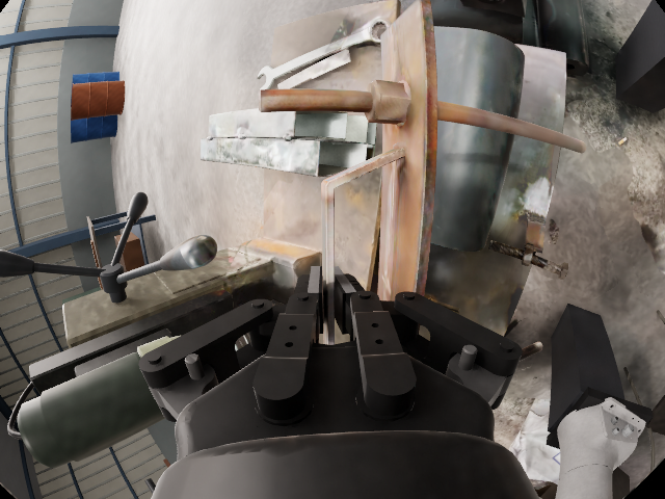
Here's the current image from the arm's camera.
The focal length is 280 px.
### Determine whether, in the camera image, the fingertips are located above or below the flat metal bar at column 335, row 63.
Below.

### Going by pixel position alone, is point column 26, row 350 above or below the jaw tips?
Below.

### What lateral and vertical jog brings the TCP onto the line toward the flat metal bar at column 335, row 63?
0.017 meters right and 0.217 meters up.

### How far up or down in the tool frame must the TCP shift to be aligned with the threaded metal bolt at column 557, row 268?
0.056 meters down.

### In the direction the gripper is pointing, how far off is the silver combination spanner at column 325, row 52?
0.274 meters.

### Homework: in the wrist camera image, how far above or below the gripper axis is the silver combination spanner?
0.240 meters up.

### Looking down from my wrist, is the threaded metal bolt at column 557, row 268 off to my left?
No.

